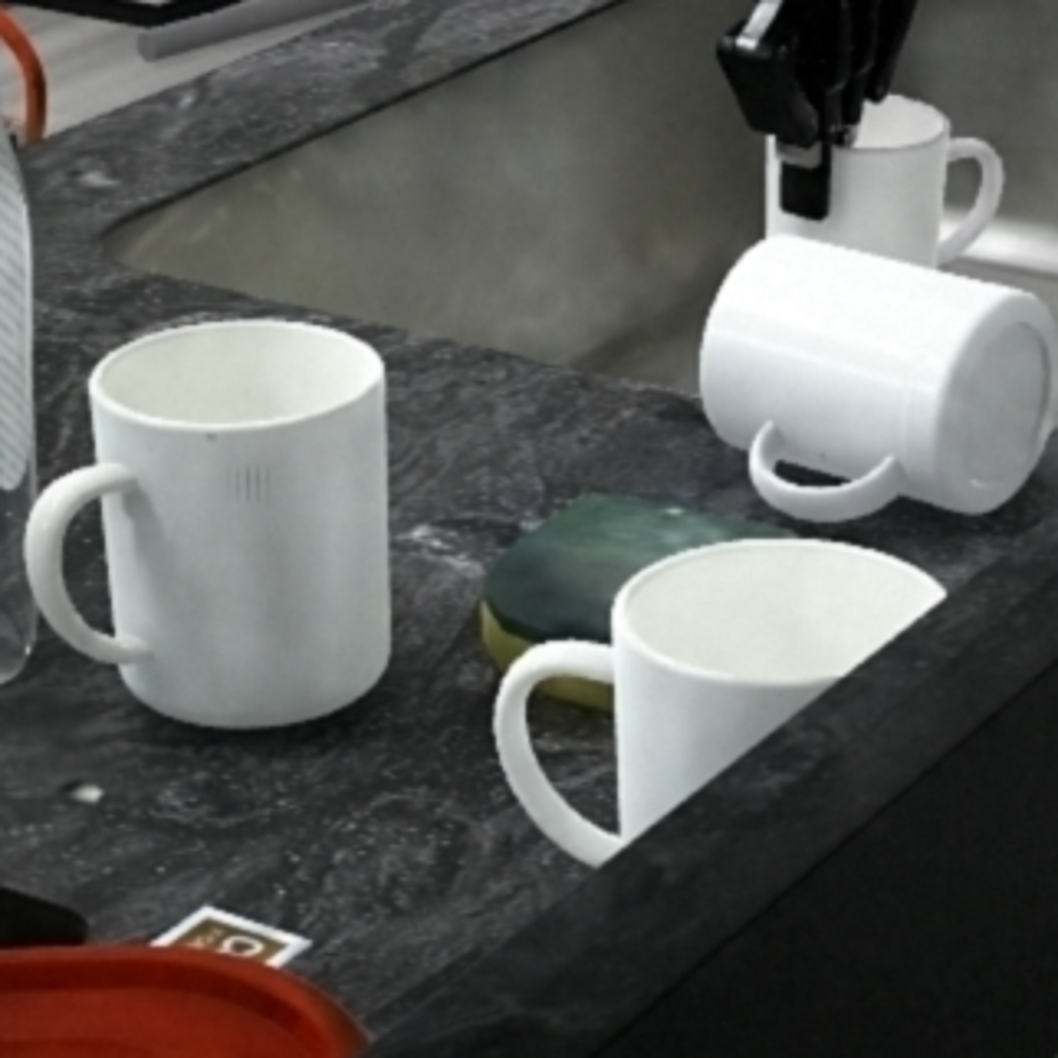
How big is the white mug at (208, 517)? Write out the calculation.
Real size: about 11.2 cm
Edge pixels: (208, 322), (208, 726)
Size in the image = 726 - 322 = 404 px
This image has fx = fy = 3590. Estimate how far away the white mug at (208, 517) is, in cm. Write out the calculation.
Distance = focal length * real size / size in the image = 3590 * 11.2 / 404 = 99.5 cm
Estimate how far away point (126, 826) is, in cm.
90.7
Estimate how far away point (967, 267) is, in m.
1.678
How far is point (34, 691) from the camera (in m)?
0.976
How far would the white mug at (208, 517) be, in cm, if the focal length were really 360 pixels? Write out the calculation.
Distance = focal length * real size / size in the image = 360 * 11.2 / 404 = 10.0 cm
